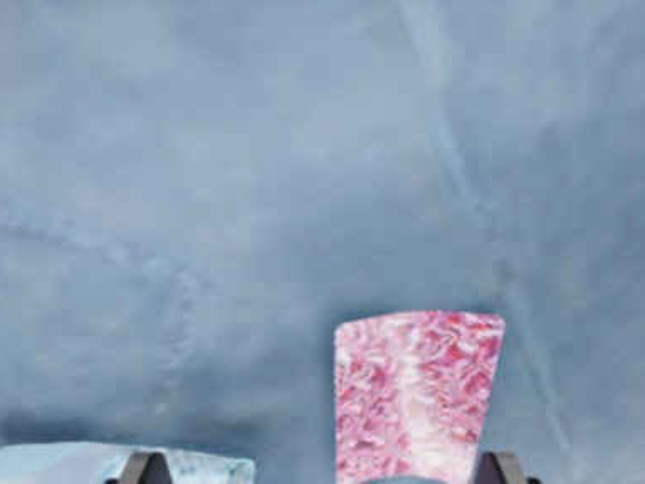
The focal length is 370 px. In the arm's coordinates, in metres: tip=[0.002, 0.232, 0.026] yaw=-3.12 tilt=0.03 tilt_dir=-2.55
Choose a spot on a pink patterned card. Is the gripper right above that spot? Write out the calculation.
Pink patterned card: pixel (402, 362)
Where the gripper would land: (323, 370)
Gap right in the picture ~ 0.028 m
Gap up in the picture ~ 0.004 m
Picture right, in the arm's axes = (cos(yaw), sin(yaw)) = (cos(-3.12), sin(-3.12)) = (-1.000, -0.022)
Picture up, in the arm's axes = (-sin(yaw), cos(yaw)) = (0.022, -1.000)
Move = gap right * picture right + gap up * picture up = 0.028 * (-1.000, -0.022) + 0.004 * (0.022, -1.000) = (-0.028, -0.005) m
Target = tip + move = (0.002, 0.232) + (-0.028, -0.005) = (-0.026, 0.227) m
Length of the move = sqrt((-0.028)**2 + (-0.005)**2) = 0.028 m
Lined up (within 0.02 m)? 0.028 >= 0.02, so no
